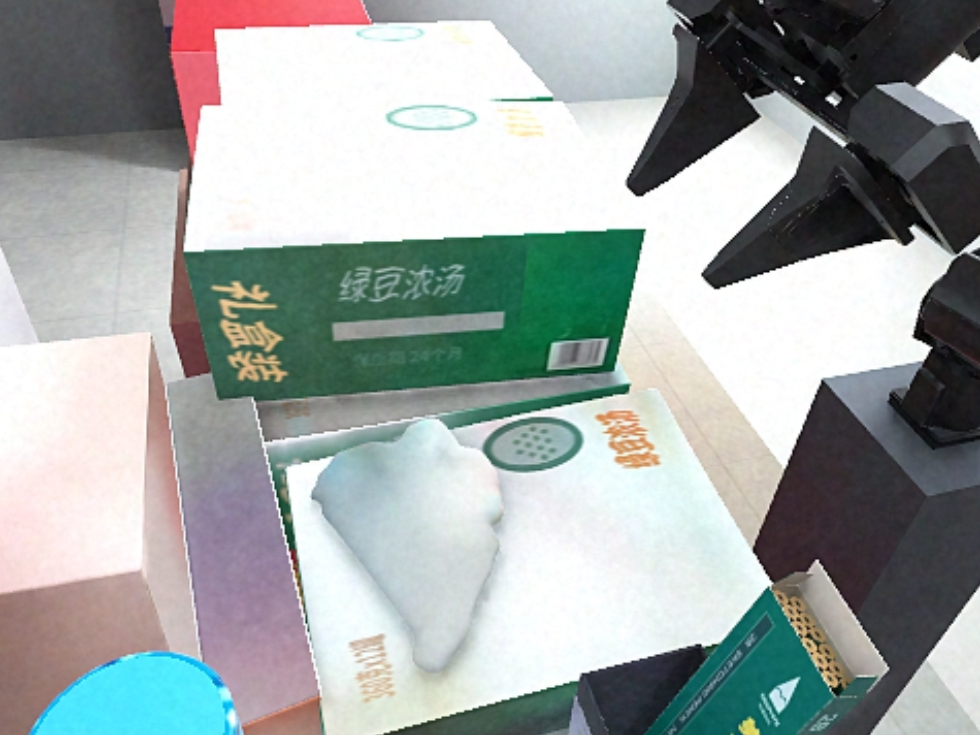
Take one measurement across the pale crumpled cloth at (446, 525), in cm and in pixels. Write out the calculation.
Actual size ≈ 9.1 cm
Edge pixels: (369, 574), (498, 493)
Size in the image = √((498 − 369)² + (574 − 493)²) = 152 px
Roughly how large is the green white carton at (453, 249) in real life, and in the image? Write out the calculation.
Actual size ≈ 28.7 cm
Edge pixels: (184, 254), (641, 246)
Size in the image = √((641 − 184)² + (254 − 246)²) = 457 px
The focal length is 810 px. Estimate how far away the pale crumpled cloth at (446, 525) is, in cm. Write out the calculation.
Distance = focal length × actual size / size in the image = 810 × 9.1 / 152 = 48.5 cm
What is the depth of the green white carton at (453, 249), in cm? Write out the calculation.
Distance = focal length × actual size / size in the image = 810 × 28.7 / 457 = 50.9 cm
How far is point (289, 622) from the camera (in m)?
0.44
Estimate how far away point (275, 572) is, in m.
0.46
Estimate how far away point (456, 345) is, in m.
0.56
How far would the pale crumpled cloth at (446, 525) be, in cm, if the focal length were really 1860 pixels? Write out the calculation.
Distance = focal length × actual size / size in the image = 1860 × 9.1 / 152 = 111.4 cm
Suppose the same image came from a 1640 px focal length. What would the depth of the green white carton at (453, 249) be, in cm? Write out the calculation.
Distance = focal length × actual size / size in the image = 1640 × 28.7 / 457 = 103.0 cm
